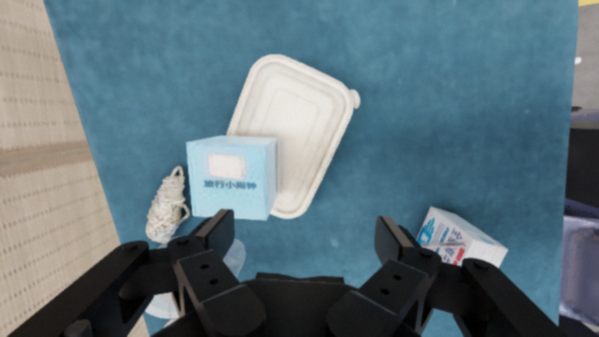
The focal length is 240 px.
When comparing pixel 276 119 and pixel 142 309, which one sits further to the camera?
pixel 276 119

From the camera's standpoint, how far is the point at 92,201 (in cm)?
85.1

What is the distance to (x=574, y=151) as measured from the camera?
0.47 metres

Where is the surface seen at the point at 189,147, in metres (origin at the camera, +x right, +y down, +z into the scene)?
(-0.098, -0.019, 0.218)

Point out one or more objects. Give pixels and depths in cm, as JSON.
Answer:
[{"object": "blue box", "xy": [240, 163], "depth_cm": 21.8}]

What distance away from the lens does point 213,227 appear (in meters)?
0.12

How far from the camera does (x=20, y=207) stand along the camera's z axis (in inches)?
25.28

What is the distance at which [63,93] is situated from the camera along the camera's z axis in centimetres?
74.2

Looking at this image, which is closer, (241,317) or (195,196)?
(241,317)

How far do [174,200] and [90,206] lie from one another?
72.7cm

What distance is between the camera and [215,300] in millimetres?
62

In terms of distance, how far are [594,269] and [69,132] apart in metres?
1.38

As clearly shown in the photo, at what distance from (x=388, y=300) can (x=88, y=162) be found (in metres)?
1.08

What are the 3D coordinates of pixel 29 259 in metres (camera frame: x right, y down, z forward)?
(-0.732, 0.247, 0.662)

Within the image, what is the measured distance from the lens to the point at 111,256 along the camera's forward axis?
0.09 meters

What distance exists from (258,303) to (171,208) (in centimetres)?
34.3

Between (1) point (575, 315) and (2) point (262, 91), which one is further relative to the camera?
(1) point (575, 315)

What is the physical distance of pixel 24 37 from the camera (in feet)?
2.08
